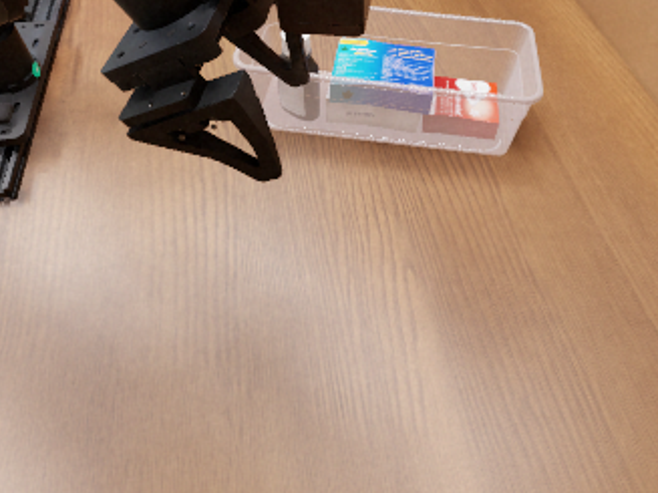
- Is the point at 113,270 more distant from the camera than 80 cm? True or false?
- false
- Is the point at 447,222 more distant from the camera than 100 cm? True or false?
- false
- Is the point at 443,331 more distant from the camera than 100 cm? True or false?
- false
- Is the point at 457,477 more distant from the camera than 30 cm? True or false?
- true
